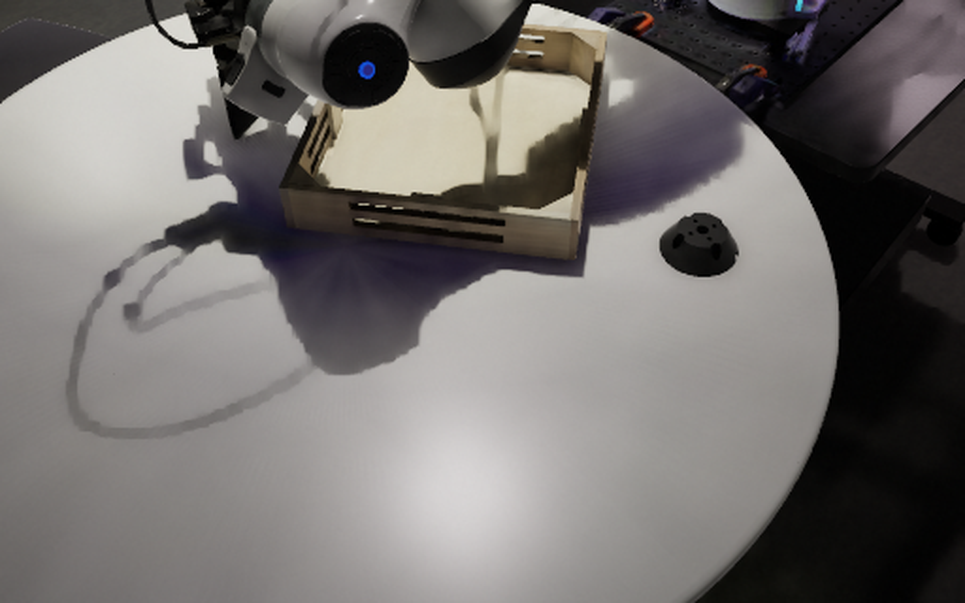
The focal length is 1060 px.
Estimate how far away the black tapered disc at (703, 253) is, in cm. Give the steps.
Actual size ≈ 6.3 cm
Endpoints: (678, 220), (719, 274)
Size in pixels = √((719 - 678)² + (274 - 220)²) = 68 px
Distance from the camera = focal length × actual size / size in pixels = 1060 × 6.3 / 68 = 98.2 cm
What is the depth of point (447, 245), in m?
1.00
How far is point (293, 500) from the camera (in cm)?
82.1
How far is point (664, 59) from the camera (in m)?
1.20
